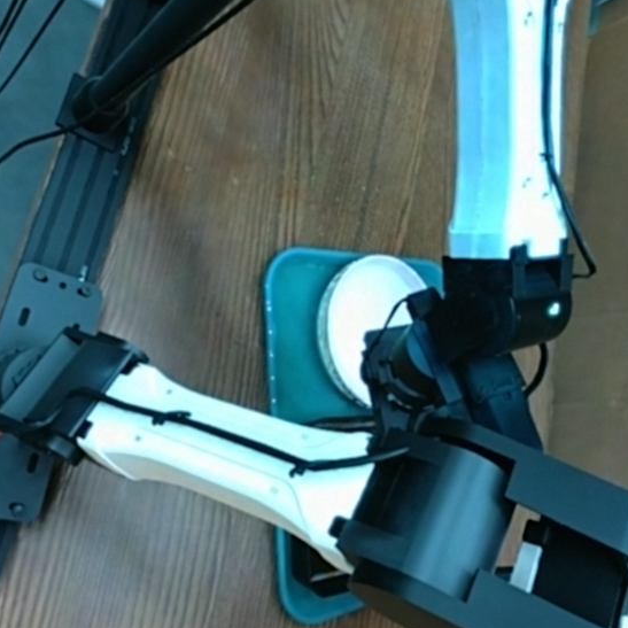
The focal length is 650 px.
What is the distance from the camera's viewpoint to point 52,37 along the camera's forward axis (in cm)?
136.5

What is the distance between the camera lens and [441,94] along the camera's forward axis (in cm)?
94.4

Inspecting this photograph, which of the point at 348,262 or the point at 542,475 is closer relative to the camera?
the point at 542,475

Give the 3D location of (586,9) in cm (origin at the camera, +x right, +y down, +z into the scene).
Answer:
(53.3, -59.4, 123.4)

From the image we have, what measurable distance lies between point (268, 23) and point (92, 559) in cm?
60.2

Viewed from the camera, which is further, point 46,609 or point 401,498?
point 46,609

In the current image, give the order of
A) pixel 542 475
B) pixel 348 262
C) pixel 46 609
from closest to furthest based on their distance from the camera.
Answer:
pixel 542 475 < pixel 46 609 < pixel 348 262

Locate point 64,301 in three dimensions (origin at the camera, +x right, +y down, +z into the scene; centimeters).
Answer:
(-20.7, -1.1, 56.6)

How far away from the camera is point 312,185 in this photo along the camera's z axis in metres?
0.782

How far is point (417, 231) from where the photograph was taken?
88.1 cm

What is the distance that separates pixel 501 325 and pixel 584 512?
0.424ft

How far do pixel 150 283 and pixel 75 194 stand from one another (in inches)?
4.16

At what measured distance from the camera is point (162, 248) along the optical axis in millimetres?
661

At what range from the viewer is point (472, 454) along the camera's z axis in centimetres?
31.3

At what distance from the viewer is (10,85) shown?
4.292ft

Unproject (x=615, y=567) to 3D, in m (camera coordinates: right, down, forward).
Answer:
(0.147, 0.123, 0.303)

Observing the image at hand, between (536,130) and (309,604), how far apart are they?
555 millimetres

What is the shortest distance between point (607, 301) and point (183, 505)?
0.732 m

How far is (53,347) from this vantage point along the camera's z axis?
0.487 metres

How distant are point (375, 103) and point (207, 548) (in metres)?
0.583

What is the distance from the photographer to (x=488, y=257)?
0.391m

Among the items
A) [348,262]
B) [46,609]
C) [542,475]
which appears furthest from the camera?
[348,262]
